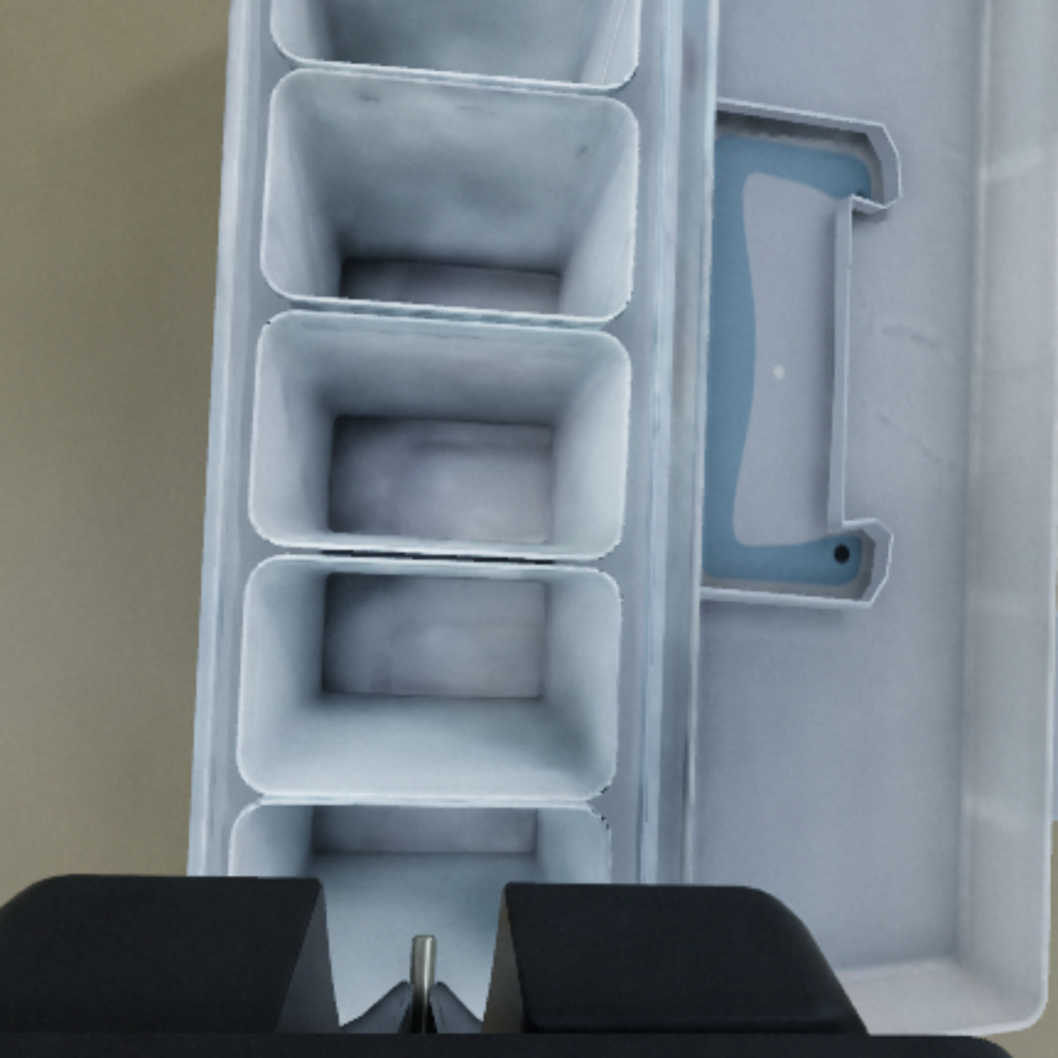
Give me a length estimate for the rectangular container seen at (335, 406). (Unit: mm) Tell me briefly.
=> I make the rectangular container seen at (335, 406) about 92 mm.
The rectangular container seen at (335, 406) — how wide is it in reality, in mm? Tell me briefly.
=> Close to 57 mm.
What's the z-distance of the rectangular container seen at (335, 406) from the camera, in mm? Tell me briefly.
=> Roughly 243 mm.
